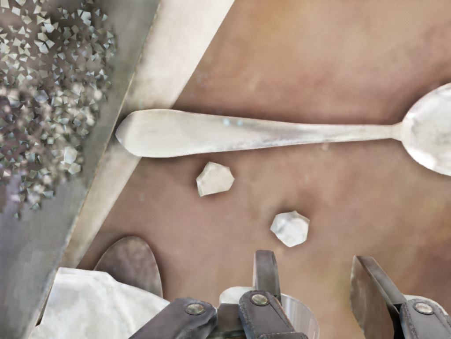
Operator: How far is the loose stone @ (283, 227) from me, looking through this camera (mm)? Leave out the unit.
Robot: 206
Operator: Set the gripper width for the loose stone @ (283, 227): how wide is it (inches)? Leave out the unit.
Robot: 0.7
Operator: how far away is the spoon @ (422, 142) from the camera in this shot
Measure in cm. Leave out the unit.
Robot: 20.0
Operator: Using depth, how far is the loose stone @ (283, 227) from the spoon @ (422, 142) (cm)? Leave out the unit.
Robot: 7.7
